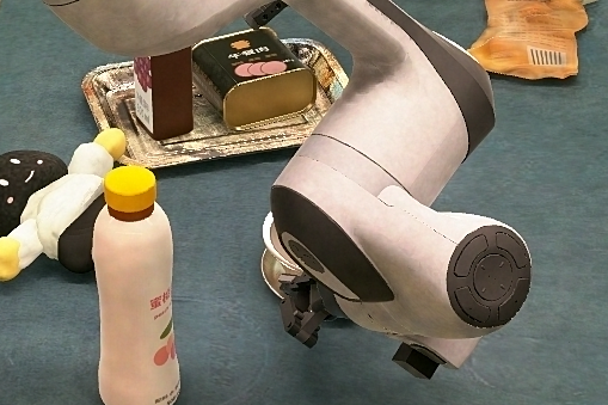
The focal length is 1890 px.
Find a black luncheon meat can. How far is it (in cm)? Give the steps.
Pixel: (231, 67)
Opposite edges: (199, 91), (303, 65)
Span in the image = √((303 − 199)² + (91 − 65)²) = 107 px
Physical span ≈ 10.6 cm
Depth = focal length × physical span / span in the image = 1890 × 10.6 / 107 = 187.2 cm
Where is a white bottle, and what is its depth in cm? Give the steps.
Pixel: (143, 278)
Opposite edges: (100, 312), (171, 308)
Span in the image = √((171 − 100)² + (312 − 308)²) = 71 px
Physical span ≈ 5.4 cm
Depth = focal length × physical span / span in the image = 1890 × 5.4 / 71 = 143.7 cm
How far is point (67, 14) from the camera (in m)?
1.141
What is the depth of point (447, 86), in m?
1.269
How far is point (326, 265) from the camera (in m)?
1.263
